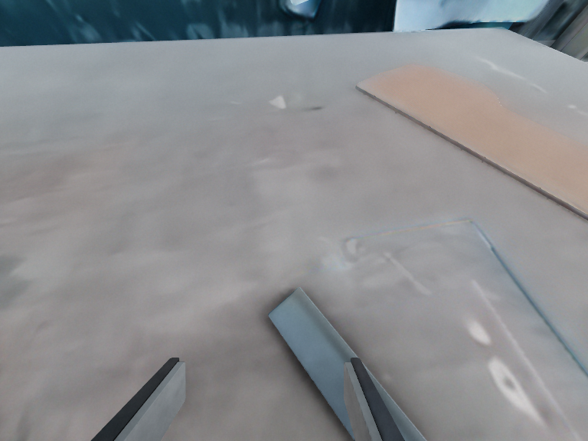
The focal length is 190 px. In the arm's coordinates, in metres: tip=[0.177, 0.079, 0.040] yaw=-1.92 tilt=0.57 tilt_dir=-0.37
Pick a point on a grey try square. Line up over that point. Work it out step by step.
Grey try square: at (321, 342)
Where the gripper would land: (274, 364)
Error right in the image ≈ 0.033 m
Error up in the image ≈ 0.013 m
Image right, in the arm's axes = (cos(yaw), sin(yaw)) = (cos(-1.92), sin(-1.92)) = (-0.342, -0.940)
Image up, in the arm's axes = (-sin(yaw), cos(yaw)) = (0.940, -0.342)
Move = error right × image right + error up × image up = 0.033 × (-0.342, -0.940) + 0.013 × (0.940, -0.342) = (0.001, -0.035) m
Target = tip + move = (0.177, 0.079) + (0.001, -0.035) = (0.178, 0.044) m
Distance to move = √(0.001² + (-0.035)²) = 0.035 m
Lined up before moving (within 0.02 m)? 0.035 ≥ 0.02, so no
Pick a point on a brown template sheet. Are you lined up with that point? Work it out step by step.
Brown template sheet: at (424, 100)
Where the gripper would land: (274, 364)
Error right in the image ≈ 0.231 m
Error up in the image ≈ 0.353 m
Image right, in the arm's axes = (cos(yaw), sin(yaw)) = (cos(-1.92), sin(-1.92)) = (-0.342, -0.940)
Image up, in the arm's axes = (-sin(yaw), cos(yaw)) = (0.940, -0.342)
Move = error right × image right + error up × image up = 0.231 × (-0.342, -0.940) + 0.353 × (0.940, -0.342) = (0.253, -0.338) m
Target = tip + move = (0.177, 0.079) + (0.253, -0.338) = (0.430, -0.259) m
Distance to move = √(0.253² + (-0.338)²) = 0.422 m
Lined up (within 0.02 m)? 0.422 ≥ 0.02, so no
